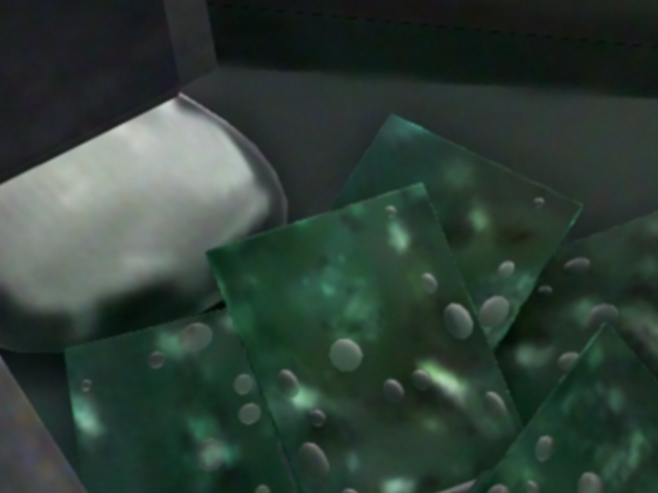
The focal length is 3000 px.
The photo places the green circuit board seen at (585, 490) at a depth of 688 mm.
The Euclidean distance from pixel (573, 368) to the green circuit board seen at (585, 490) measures 28 mm.
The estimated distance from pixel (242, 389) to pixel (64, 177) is 70 mm.
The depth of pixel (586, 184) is 759 mm.
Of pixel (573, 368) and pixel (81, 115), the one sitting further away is pixel (573, 368).
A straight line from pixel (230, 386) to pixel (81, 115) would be 318 mm long.
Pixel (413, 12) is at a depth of 774 mm.
